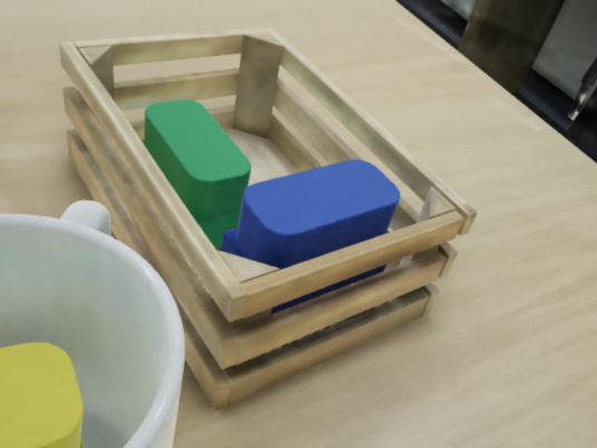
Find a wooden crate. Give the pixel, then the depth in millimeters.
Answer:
(122, 174), 244 millimeters

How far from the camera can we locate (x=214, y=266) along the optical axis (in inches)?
7.35

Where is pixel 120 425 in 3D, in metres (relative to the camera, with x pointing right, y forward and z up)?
(-0.056, 0.191, -0.063)

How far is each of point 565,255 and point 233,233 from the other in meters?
0.196

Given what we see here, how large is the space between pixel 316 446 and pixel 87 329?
0.094 meters

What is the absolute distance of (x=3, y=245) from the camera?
148 millimetres

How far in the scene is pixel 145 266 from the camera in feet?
0.462

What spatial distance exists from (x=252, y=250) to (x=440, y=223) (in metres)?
0.072

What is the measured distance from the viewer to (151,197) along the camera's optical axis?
0.705ft

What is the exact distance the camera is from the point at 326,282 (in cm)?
20.4

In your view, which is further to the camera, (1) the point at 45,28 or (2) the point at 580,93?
(2) the point at 580,93

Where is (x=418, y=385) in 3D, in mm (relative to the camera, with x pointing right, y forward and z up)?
(49, 243, -66)

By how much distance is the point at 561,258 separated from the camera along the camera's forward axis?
32.2cm

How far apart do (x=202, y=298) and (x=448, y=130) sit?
252mm

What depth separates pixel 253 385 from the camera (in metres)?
0.221

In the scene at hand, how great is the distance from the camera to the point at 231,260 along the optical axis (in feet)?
0.623

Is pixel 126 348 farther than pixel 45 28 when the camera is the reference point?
No

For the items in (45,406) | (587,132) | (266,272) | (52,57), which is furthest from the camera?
(587,132)
